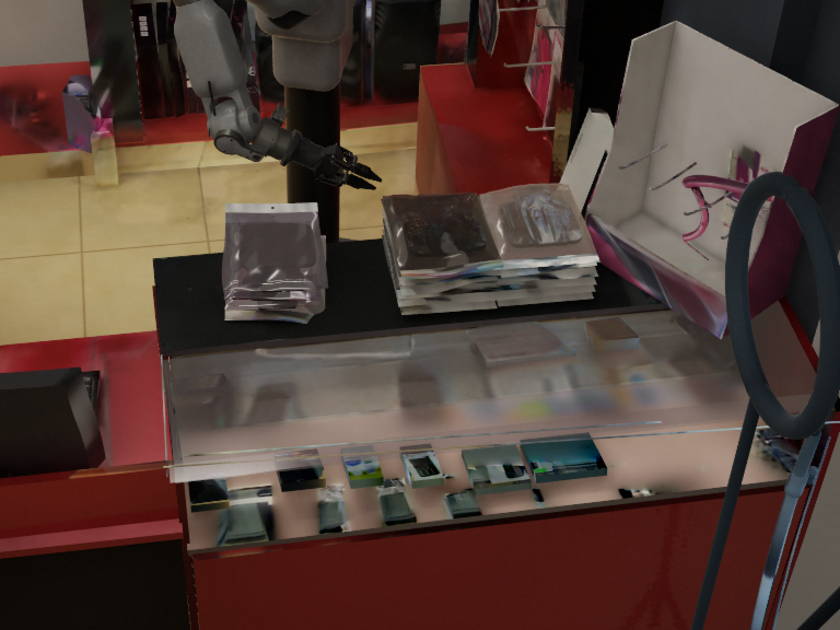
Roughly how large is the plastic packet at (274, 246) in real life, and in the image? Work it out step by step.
True span ~ 18.5 cm
Edges: (225, 248), (323, 246)
Span in pixels = sqrt((323 - 225)**2 + (248 - 246)**2) = 98 px
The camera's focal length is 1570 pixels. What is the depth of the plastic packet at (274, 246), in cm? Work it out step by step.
Distance from the camera = focal length * true span / span in pixels = 1570 * 18.5 / 98 = 296.4 cm
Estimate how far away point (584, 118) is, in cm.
361.9
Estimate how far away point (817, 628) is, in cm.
218.2
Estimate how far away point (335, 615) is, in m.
2.975
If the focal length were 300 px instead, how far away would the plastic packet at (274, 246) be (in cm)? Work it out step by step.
Distance from the camera = focal length * true span / span in pixels = 300 * 18.5 / 98 = 56.6 cm
